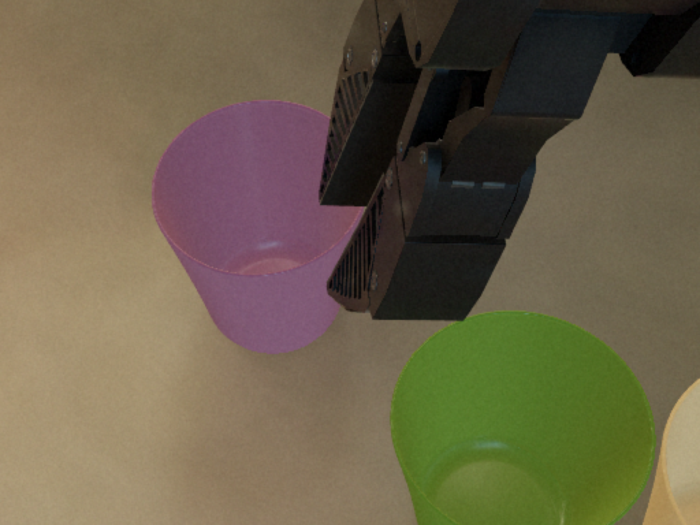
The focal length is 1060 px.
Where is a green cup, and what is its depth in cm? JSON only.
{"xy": [480, 472], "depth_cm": 39.8}
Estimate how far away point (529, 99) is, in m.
0.198
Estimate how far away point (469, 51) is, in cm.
17.8
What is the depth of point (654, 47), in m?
0.186
